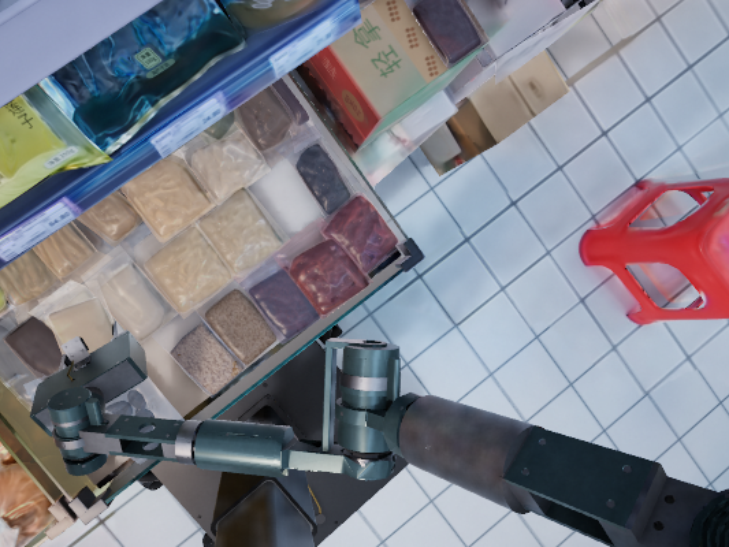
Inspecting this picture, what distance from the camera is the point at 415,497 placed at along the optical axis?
1.846 metres

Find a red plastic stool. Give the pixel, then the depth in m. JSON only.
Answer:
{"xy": [724, 234], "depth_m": 1.519}

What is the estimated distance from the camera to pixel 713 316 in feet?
5.443

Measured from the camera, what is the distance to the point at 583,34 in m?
1.959

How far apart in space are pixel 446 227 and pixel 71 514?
135.6 cm

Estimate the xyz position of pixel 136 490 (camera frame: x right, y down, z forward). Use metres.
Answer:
(-0.702, 0.666, 1.686)

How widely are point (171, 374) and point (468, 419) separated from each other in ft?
2.153

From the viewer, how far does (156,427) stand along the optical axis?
61.3 centimetres

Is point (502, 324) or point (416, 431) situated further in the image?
point (502, 324)

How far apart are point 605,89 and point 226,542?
1867mm

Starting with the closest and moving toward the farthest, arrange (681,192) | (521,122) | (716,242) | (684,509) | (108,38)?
(684,509)
(108,38)
(521,122)
(716,242)
(681,192)

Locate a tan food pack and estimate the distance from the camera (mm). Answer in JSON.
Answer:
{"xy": [177, 192], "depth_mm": 919}

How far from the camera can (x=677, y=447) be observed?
202.1 centimetres

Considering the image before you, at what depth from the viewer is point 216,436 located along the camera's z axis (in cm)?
58.4

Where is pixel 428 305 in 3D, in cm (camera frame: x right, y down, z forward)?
(21.3, 10.7, 185.6)

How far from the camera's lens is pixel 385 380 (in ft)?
1.812

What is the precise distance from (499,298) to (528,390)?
12.99 inches

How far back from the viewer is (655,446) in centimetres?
200.6

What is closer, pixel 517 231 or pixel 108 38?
pixel 108 38

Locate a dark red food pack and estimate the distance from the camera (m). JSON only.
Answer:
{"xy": [327, 265], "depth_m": 0.952}
